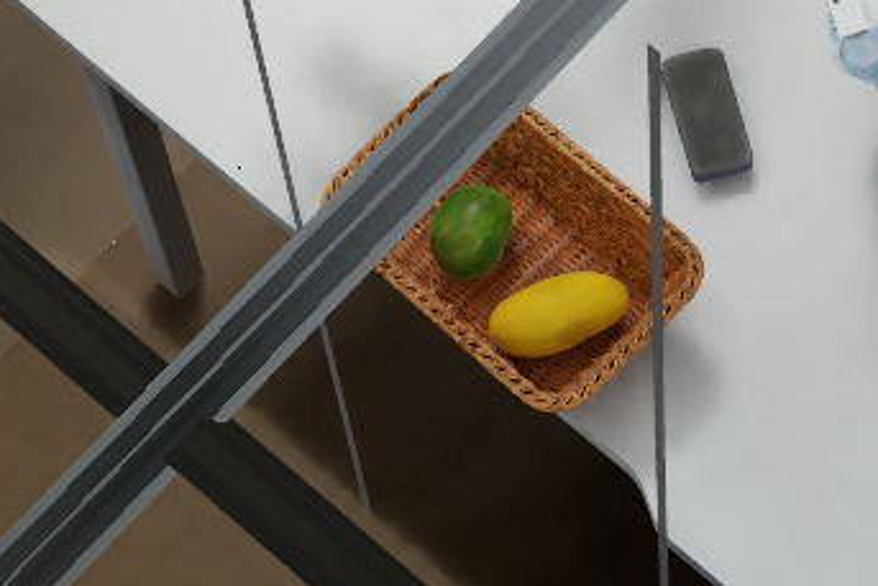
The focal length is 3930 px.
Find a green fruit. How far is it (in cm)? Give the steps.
Position in the image: (467, 223)
Endpoints: (469, 187), (469, 278)
Apparent size = 278 - 187 = 91 px
Real size ~ 7.6 cm
Depth = focal length * real size / apparent size = 3930 * 7.6 / 91 = 328.2 cm
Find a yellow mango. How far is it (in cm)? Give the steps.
Position in the image: (528, 323)
Endpoints: (496, 342), (619, 281)
Apparent size = sqrt((619 - 496)**2 + (342 - 281)**2) = 137 px
Real size ~ 11.3 cm
Depth = focal length * real size / apparent size = 3930 * 11.3 / 137 = 324.2 cm
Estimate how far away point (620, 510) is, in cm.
400.4
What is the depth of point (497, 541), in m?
4.000
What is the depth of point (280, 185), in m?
3.354
